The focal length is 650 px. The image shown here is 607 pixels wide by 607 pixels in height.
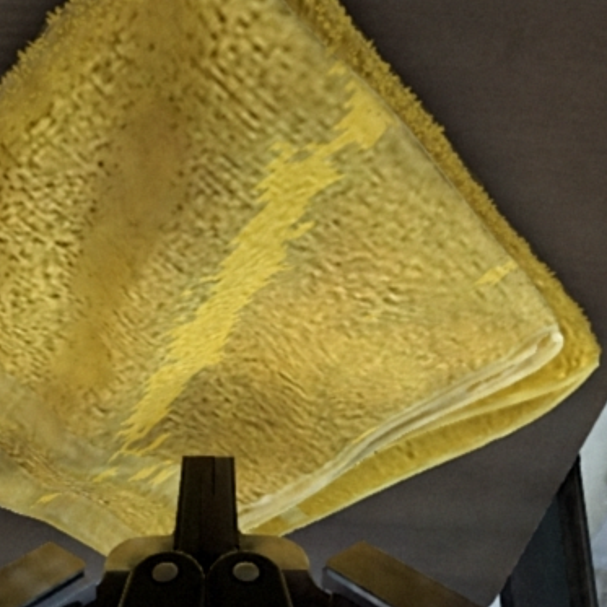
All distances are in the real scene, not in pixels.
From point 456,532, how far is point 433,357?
10.9cm

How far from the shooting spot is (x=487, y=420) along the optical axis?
22.4cm

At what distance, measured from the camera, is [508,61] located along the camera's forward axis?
16.5cm

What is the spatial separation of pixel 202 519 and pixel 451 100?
0.383 ft

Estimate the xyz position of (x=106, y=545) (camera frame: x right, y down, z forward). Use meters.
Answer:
(-0.071, 0.087, 0.228)

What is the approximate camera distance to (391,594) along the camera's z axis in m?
0.095

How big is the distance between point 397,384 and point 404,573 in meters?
0.107

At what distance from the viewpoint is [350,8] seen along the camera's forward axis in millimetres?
153

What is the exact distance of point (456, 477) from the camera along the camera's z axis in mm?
255

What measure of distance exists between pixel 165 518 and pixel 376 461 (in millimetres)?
77

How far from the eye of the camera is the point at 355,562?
4.00 inches

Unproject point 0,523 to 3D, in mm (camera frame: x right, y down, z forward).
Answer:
(-121, 87, 246)

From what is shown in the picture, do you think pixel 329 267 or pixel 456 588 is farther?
pixel 456 588

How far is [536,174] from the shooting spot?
0.604 feet

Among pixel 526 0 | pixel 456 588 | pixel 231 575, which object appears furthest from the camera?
pixel 456 588

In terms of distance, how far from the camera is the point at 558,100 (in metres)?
0.173
